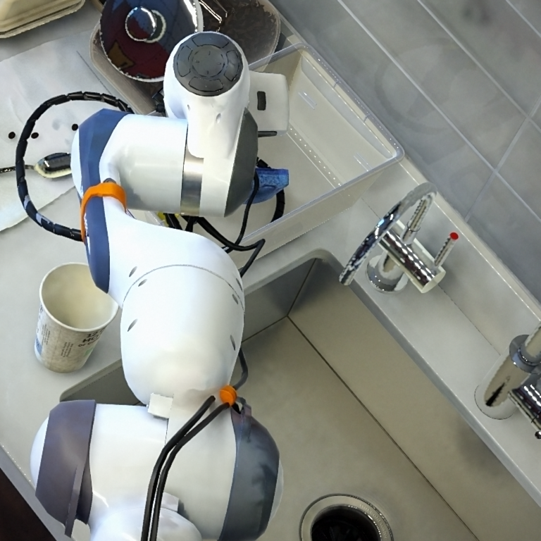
Input: Distance of pixel (307, 256) from the lens?
A: 5.8m
B: 1.7m
C: 3.8m
D: 2.5m
Output: D
Input: Camera-to-small faucet handle seen at (451, 244) range?
A: 1.2m
B: 1.7m
C: 2.4m
Output: C
Input: distance camera the paper cup seen at (59, 341)
A: 4.6m
B: 1.1m
C: 2.3m
Output: C
Input: At what distance from the camera does the metal spoon seen at (52, 162) appear?
A: 8.2m
B: 2.5m
C: 4.5m
Output: B
